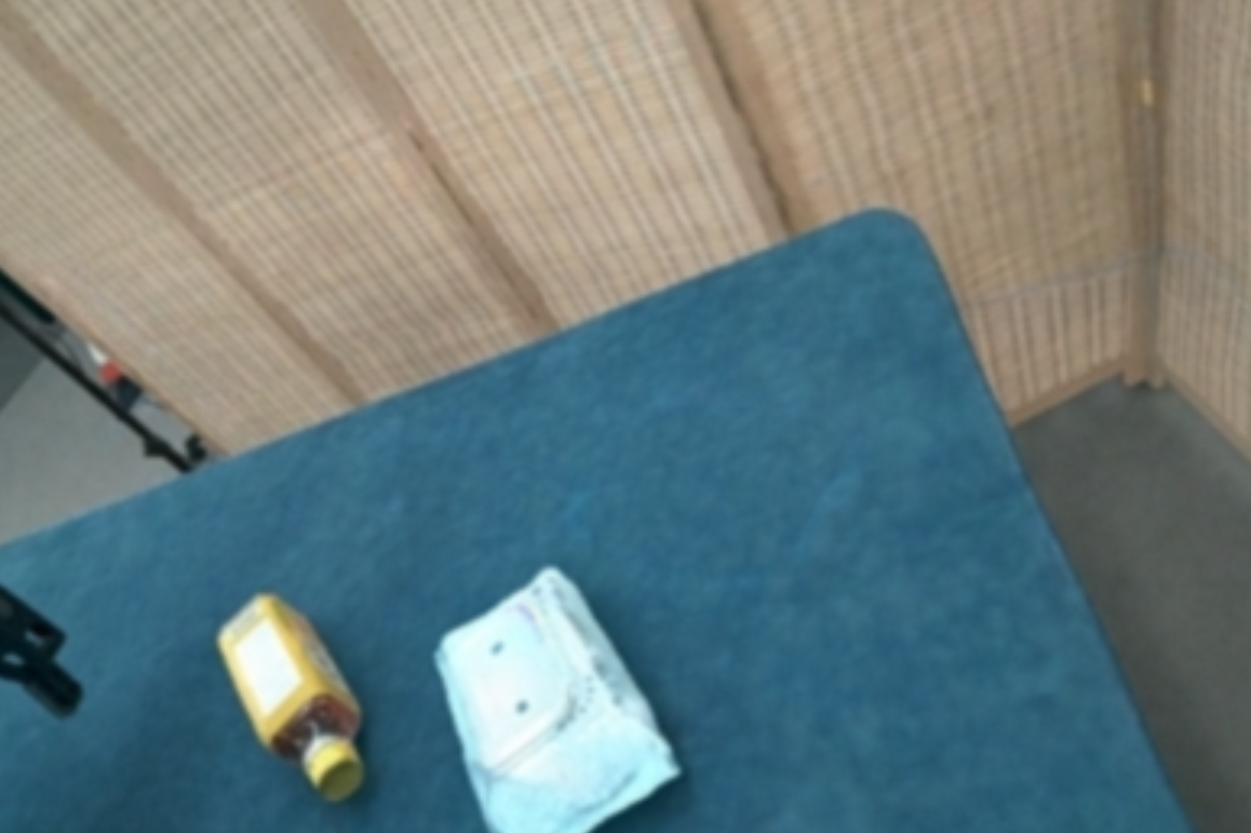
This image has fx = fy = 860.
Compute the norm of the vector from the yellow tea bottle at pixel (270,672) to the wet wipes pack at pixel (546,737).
27 centimetres
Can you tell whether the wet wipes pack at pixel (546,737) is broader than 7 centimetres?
yes
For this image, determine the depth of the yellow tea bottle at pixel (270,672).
64 centimetres
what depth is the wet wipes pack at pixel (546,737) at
48 centimetres
